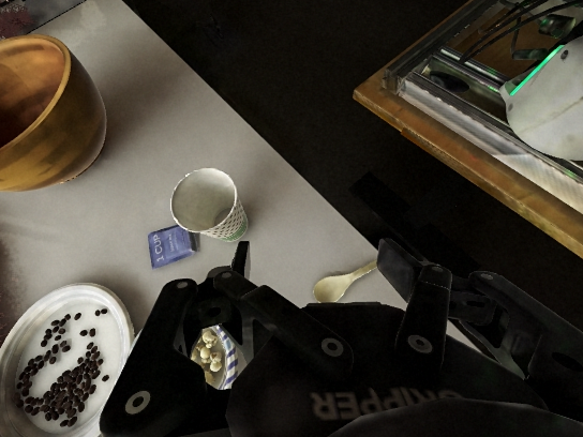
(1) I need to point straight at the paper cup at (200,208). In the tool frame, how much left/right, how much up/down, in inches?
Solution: left: 5.2, then down: 1.5
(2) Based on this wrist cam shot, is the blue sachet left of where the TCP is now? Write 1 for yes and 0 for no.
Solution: 1
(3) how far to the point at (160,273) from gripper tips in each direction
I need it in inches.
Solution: left: 8.1, then down: 5.8, then forward: 7.7
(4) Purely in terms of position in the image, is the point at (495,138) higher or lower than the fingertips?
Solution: higher
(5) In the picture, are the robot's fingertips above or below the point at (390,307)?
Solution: above
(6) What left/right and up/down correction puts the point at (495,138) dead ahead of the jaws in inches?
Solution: right: 12.8, then up: 2.6
